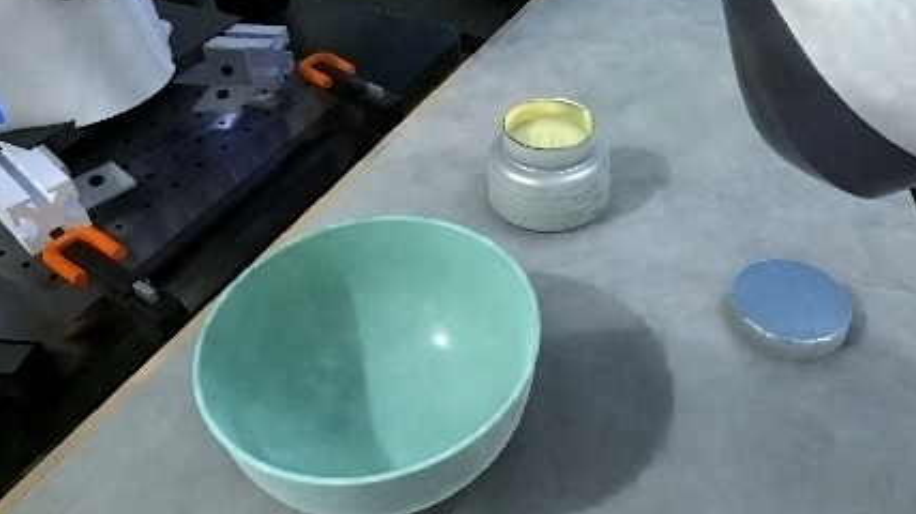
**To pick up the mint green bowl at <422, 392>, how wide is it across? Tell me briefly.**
Somewhere near 15.0 cm.

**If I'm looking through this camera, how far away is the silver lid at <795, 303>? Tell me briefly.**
About 41.8 cm.

